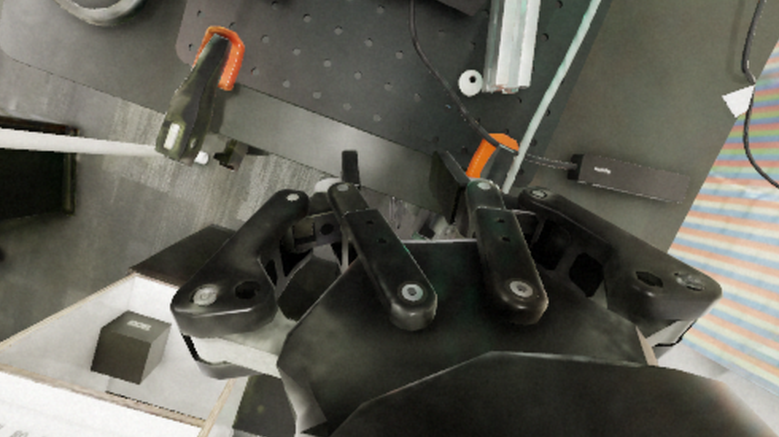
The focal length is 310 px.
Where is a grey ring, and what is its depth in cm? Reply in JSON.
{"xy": [112, 15], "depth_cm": 24.0}
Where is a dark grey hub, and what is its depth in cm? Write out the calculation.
Position in the image: (647, 178)
Edge pixels: (577, 166), (686, 190)
Size in pixels = √((686 − 577)² + (190 − 166)²) = 112 px
True size ≈ 9.5 cm
Depth = focal length × true size ÷ size in pixels = 310 × 9.5 ÷ 112 = 26.3 cm
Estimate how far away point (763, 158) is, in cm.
65.6
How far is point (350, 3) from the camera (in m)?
0.240
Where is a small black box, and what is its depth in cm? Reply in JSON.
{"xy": [156, 328], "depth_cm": 67.3}
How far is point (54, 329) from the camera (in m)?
0.501
